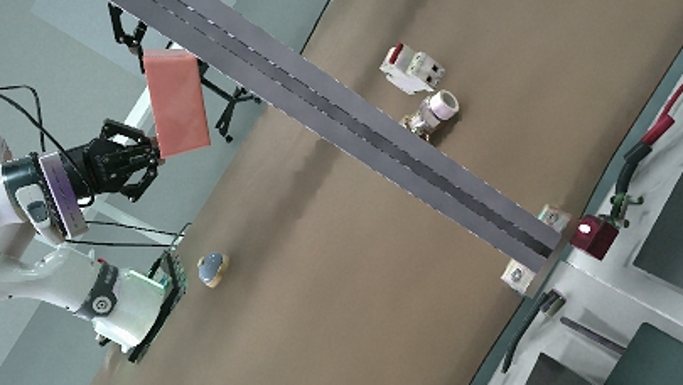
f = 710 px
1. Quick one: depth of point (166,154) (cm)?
100.9 cm
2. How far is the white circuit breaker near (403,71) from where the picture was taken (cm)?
96.7 cm
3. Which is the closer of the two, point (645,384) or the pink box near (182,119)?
point (645,384)
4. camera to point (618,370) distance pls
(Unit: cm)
48.5 cm
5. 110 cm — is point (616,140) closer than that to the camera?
yep
